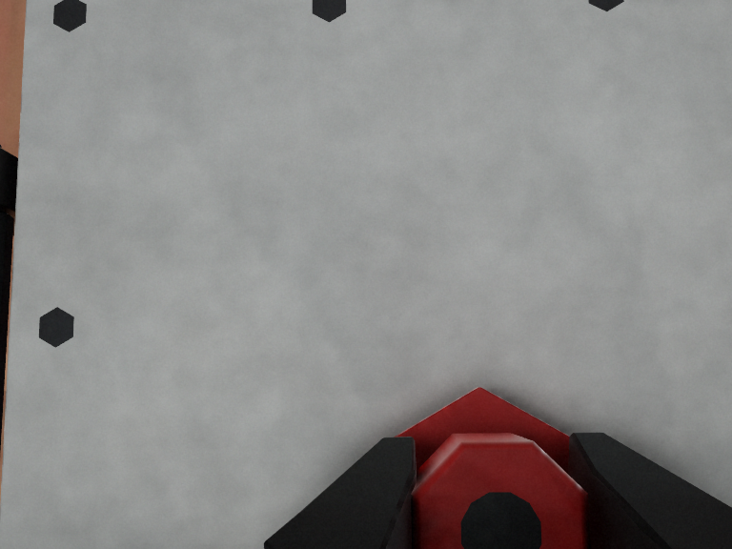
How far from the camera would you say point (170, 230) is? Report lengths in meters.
I'd say 0.121 m.
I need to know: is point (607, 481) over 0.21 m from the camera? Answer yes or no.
no
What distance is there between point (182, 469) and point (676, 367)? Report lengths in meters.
Close to 0.068 m.
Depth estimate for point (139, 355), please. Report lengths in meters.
Close to 0.119 m.
